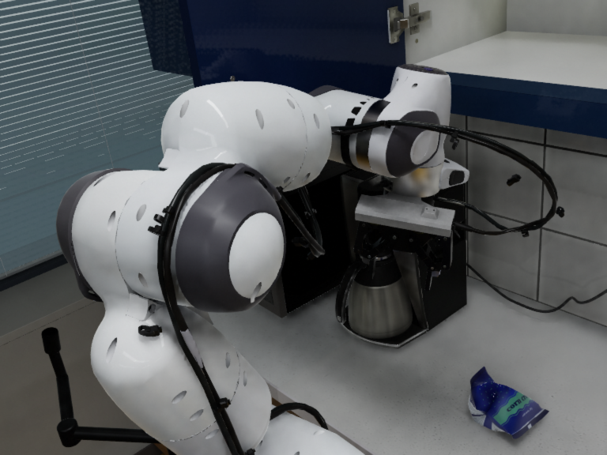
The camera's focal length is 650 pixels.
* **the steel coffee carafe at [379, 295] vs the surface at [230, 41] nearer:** The surface at [230, 41]
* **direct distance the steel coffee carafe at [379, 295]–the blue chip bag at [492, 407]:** 352 millimetres
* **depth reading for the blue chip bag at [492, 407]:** 1234 millimetres
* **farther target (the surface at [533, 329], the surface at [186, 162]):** The surface at [533, 329]
